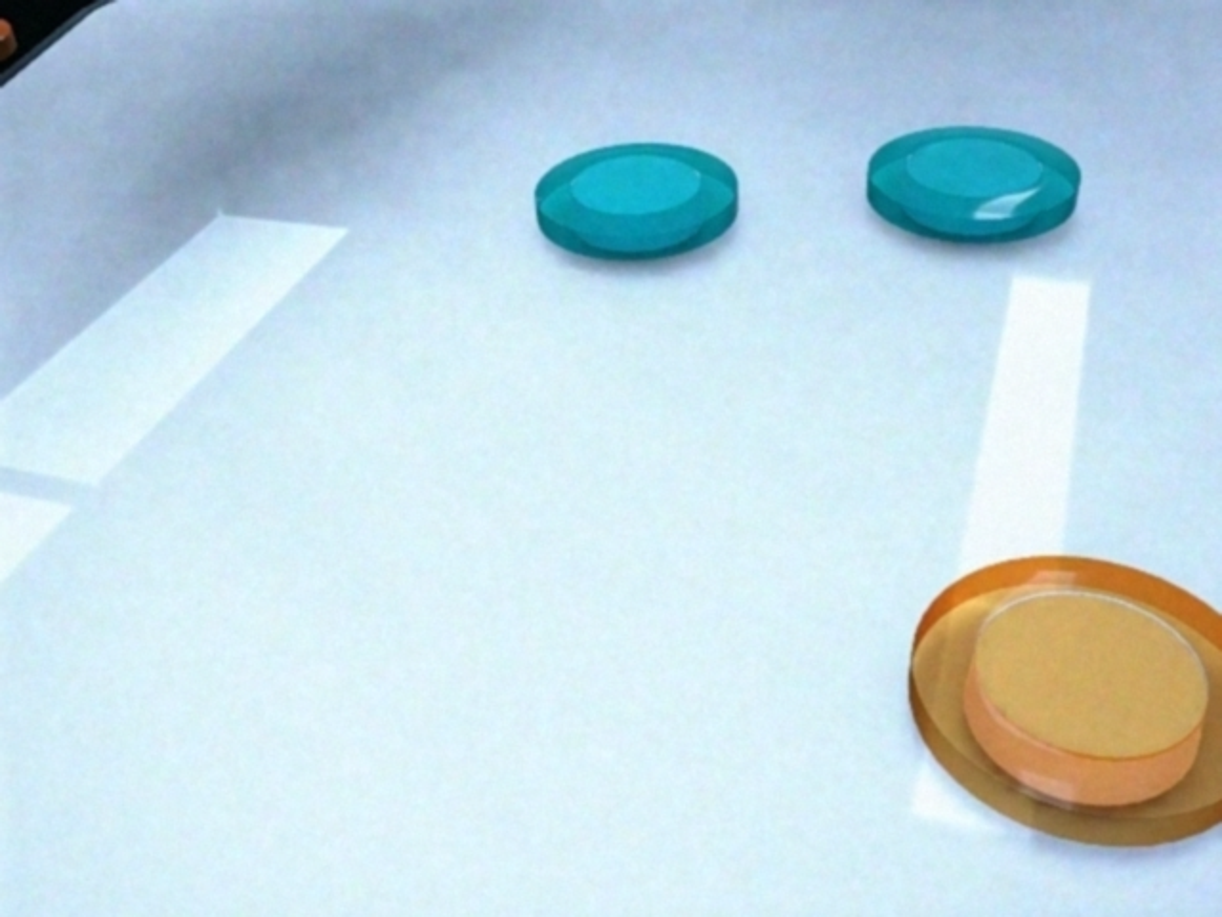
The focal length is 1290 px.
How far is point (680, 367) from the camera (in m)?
0.15
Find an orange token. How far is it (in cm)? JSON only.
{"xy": [1068, 673], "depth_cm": 10.5}
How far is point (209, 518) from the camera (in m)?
0.14
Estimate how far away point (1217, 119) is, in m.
0.20
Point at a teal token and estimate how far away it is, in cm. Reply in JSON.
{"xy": [949, 167], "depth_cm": 17.7}
